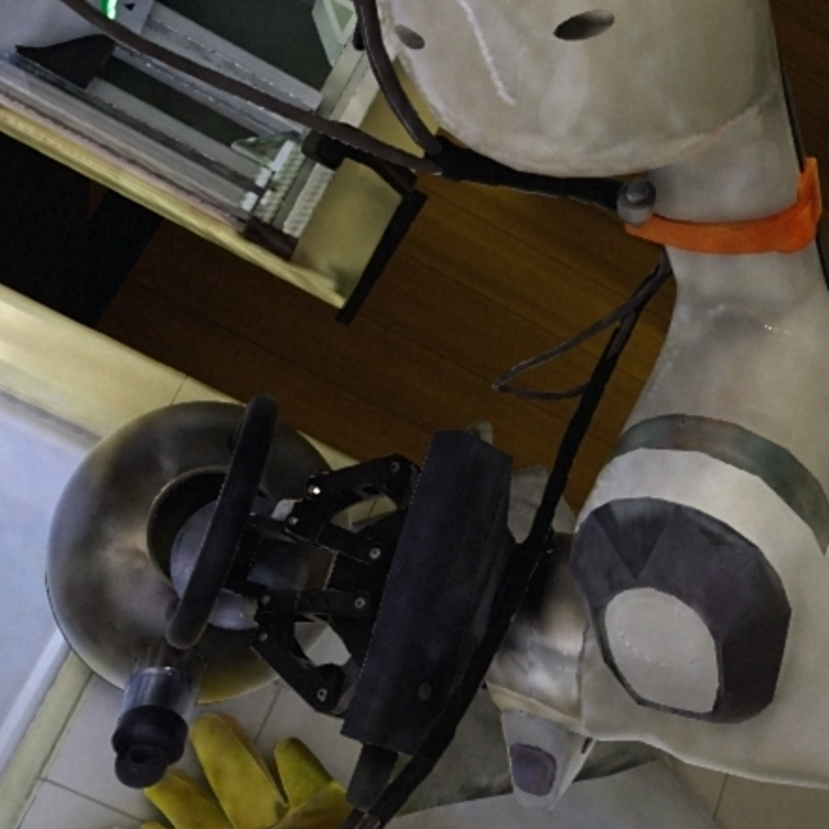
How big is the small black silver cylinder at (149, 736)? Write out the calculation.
True size: about 6.7 cm
Endpoints: (135, 789), (168, 667)
Apparent size = sqrt((168 - 135)^2 + (789 - 667)^2) = 126 px
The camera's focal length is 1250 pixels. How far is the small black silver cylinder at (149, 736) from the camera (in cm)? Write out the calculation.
Depth = focal length * true size / apparent size = 1250 * 6.7 / 126 = 66.5 cm
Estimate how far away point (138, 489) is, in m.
0.716
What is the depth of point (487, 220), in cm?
206.2
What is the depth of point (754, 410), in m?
0.478
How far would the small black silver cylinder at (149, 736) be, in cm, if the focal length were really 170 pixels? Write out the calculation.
Depth = focal length * true size / apparent size = 170 * 6.7 / 126 = 9.0 cm
